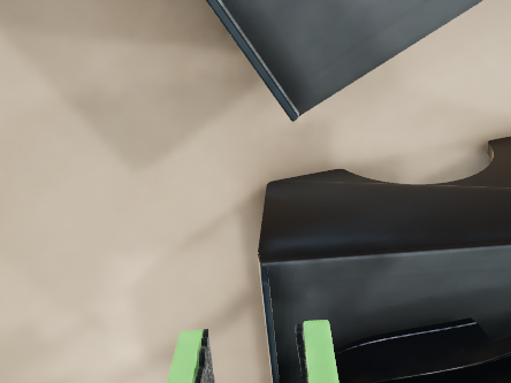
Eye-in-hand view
How far past the fingertips, in the pointing direction, is the surface at (212, 166)?
a: 3.6 in
b: 0.9 in
c: 7.3 in
d: 1.8 in
a

Please find the distance between the surface at (274, 143) and the gripper's fingertips.
a: 4.2 in
b: 0.9 in
c: 2.5 in
d: 1.5 in
a

Looking at the image, does the surface at (212, 166) sit to the right of the end effector?
a: No
b: Yes
a

